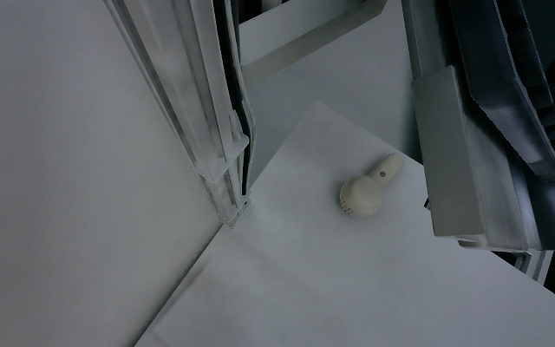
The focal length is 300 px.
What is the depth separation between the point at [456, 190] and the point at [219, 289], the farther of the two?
~33.6 centimetres.
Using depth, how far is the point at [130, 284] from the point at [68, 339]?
~5.9 centimetres.
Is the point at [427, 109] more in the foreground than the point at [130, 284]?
Yes.
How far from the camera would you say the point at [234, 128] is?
~22.8 centimetres.
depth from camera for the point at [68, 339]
~23.1 centimetres.
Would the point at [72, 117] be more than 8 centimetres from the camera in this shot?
Yes.
